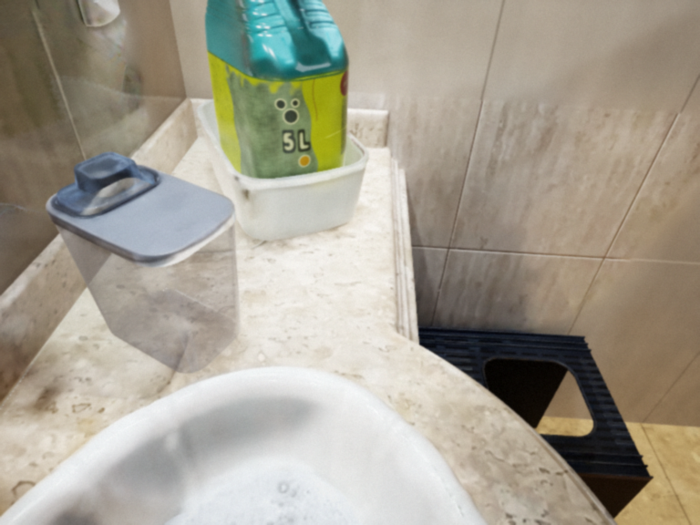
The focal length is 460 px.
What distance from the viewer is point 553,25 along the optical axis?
68.4 cm

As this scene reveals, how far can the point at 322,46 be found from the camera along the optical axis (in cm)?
47.6

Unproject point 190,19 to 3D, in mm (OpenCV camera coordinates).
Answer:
(-245, -373, 703)

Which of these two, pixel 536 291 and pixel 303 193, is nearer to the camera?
pixel 303 193

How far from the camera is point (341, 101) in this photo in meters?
0.511

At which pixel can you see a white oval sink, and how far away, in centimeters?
(322, 422), 40.5 centimeters

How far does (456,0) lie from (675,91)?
15.32 inches

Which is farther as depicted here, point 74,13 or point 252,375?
point 74,13

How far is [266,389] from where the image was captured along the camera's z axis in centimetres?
39.4

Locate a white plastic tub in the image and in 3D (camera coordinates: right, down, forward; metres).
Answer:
(285, 208), at (-0.077, -0.065, 0.546)

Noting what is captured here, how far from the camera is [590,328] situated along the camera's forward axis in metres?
1.078

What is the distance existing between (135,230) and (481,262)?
0.767 m

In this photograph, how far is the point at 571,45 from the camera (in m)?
0.699

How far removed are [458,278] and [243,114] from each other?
64.0 centimetres

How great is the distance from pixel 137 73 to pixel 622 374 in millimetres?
1256

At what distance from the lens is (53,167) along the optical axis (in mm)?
453

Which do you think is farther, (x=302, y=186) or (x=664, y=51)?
(x=664, y=51)

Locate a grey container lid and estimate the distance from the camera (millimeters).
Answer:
(128, 231), 341 millimeters

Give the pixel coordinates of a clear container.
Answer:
(160,324)

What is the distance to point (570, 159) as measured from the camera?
2.678ft

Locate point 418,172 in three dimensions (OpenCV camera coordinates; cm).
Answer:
(12.7, -16.6, 84.6)
